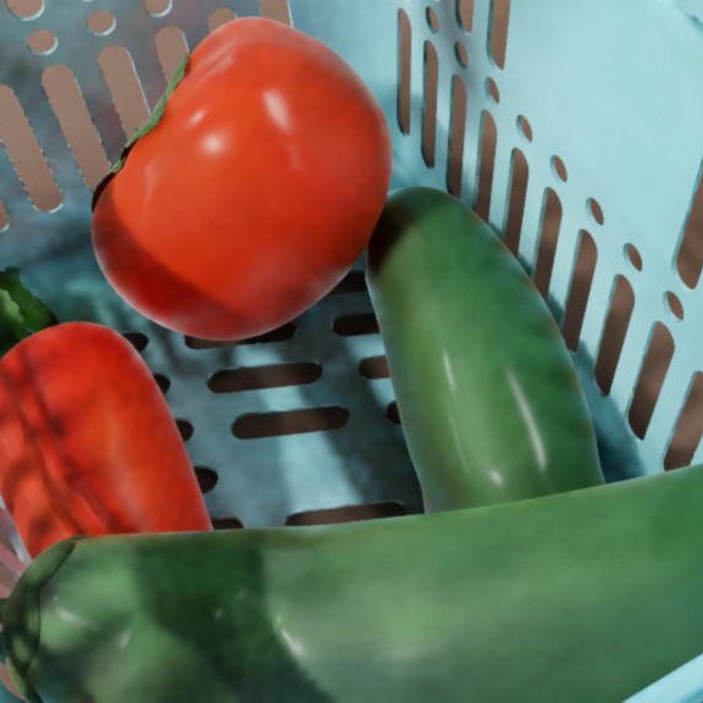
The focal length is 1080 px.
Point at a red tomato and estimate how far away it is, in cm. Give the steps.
Position in the image: (284, 136)
Endpoints: (158, 324), (340, 55)
Size in pixels = sqrt((340 - 158)^2 + (324 - 55)^2) = 325 px
True size ≈ 8.7 cm
Depth = focal length * true size / size in pixels = 1080 * 8.7 / 325 = 28.9 cm
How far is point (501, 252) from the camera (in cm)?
29.9
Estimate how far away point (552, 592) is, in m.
0.200
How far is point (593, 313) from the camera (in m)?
0.287
